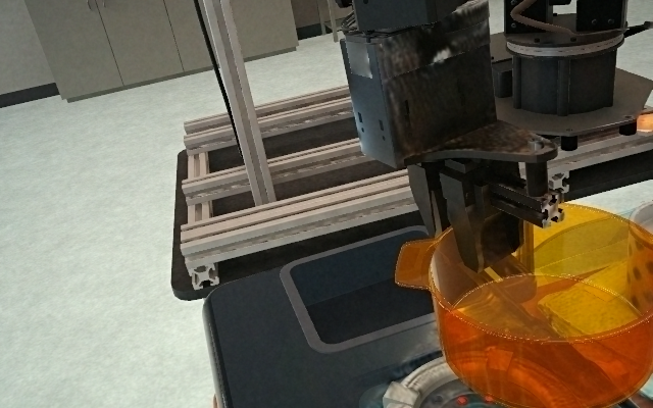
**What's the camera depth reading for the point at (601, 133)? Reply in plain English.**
Roughly 50.1 cm.

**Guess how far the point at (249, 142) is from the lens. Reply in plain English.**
53.2 cm.

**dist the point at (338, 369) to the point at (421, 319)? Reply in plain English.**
It comes to 5.6 cm.

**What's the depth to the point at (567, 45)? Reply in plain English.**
It's about 47.2 cm away.

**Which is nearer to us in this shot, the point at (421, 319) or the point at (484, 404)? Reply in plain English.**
The point at (484, 404) is nearer.

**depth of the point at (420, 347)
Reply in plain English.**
Close to 31.3 cm.

